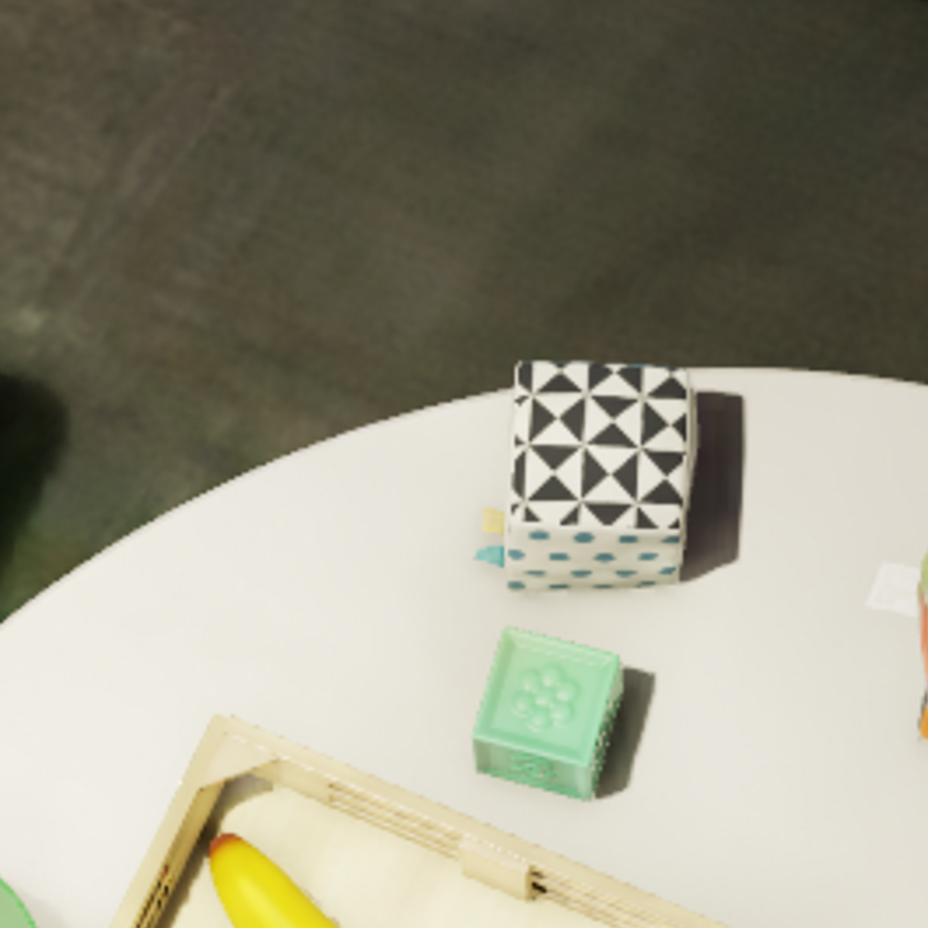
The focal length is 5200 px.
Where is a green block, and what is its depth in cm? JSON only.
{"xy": [537, 702], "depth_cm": 229.8}
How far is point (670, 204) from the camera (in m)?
3.25
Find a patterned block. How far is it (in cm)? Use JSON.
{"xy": [600, 456], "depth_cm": 231.3}
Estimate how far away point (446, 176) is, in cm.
325.1
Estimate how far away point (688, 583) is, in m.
2.38
